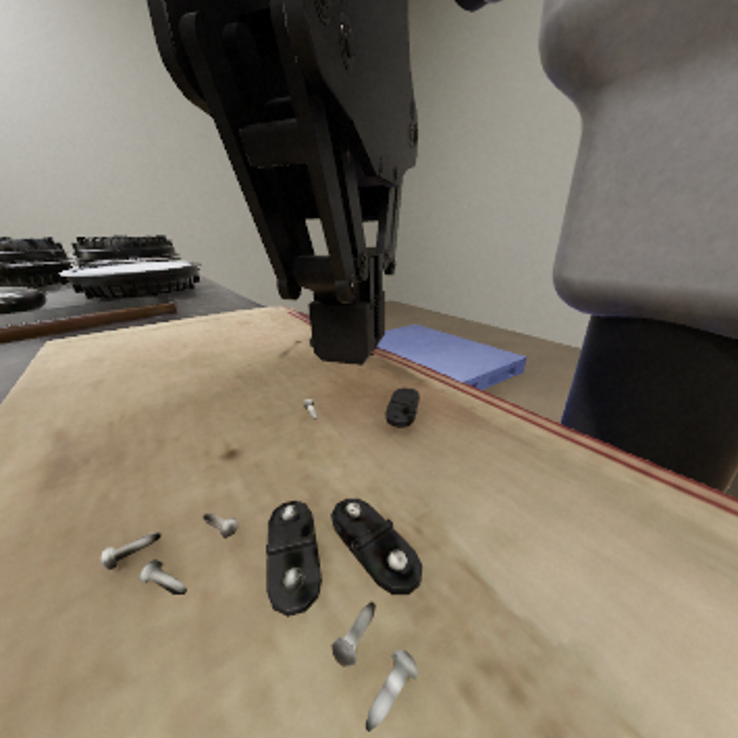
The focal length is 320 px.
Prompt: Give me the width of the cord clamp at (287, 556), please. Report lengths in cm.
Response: 1 cm

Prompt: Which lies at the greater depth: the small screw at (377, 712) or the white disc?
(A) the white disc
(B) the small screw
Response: (A)

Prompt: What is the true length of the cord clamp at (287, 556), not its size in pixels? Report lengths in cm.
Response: 2 cm

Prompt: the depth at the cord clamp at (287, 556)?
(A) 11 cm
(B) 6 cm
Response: (B)

